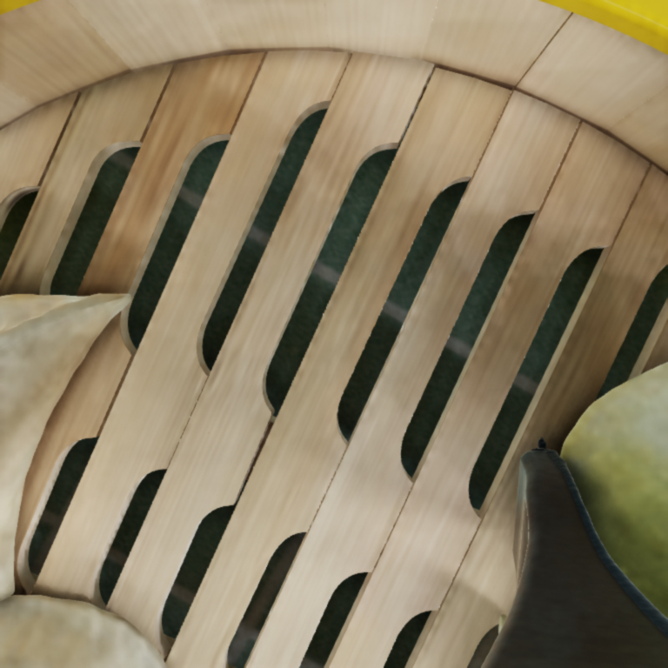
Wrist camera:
(1) How far does the camera sit from the point at [31, 256]? Tell me briefly.
Solution: The range from the camera to the point at [31, 256] is 128 mm.
(2) How far does the point at [558, 518] lie from the point of view of this shot? Tell me briefly.
Solution: Along the camera's viewing axis, the point at [558, 518] is 92 mm out.
(3) Camera distance of the point at [76, 66]? Tell me briefly.
Solution: The range from the camera to the point at [76, 66] is 117 mm.
(4) What's the z-distance of the point at [365, 588] from the camera? Tell me briefly.
Solution: In this image, the depth of the point at [365, 588] is roughly 129 mm.
